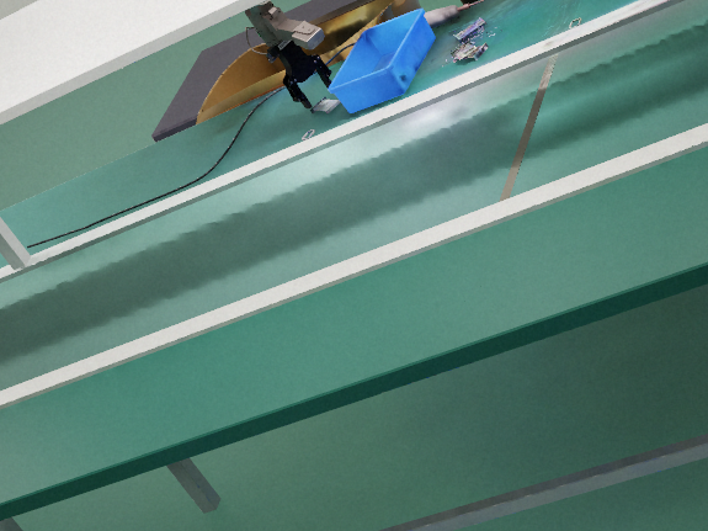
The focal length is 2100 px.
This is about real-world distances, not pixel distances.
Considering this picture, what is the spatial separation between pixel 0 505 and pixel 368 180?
0.898 meters

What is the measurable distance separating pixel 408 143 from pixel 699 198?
0.904 metres

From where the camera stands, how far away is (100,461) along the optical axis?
357.1 centimetres

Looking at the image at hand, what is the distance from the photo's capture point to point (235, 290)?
3.839 m

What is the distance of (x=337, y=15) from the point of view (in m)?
4.911

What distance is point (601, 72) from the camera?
3707 millimetres

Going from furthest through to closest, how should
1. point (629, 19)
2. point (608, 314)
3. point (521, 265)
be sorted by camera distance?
point (629, 19), point (521, 265), point (608, 314)

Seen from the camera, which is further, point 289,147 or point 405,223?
point 289,147

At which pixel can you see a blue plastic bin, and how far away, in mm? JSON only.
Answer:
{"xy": [362, 72], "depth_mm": 4282}

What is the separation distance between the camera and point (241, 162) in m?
4.332

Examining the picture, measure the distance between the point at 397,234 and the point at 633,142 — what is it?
462mm

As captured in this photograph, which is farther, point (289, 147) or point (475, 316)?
point (289, 147)

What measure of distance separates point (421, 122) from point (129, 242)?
726 mm

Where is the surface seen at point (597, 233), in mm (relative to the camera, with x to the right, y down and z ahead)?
(374, -49, 3232)

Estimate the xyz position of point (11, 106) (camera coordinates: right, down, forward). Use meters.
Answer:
(-0.590, -0.274, 3.619)

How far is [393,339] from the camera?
332.9 cm

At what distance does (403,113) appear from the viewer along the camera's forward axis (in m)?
4.049

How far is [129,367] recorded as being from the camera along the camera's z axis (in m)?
3.815
